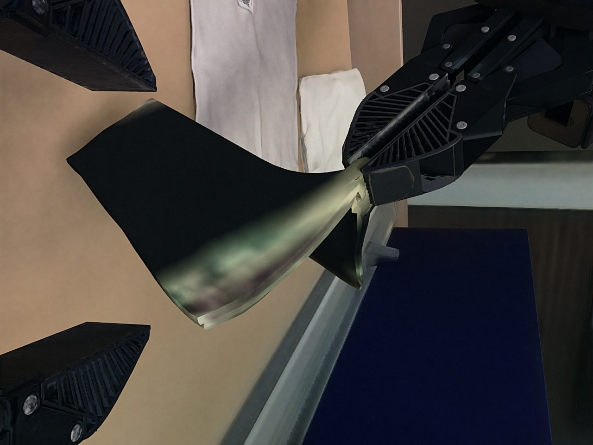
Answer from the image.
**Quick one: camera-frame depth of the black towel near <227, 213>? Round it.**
Close to 22 centimetres.

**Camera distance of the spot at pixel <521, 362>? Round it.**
About 70 centimetres from the camera.

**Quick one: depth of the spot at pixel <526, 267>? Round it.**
Its depth is about 93 centimetres.

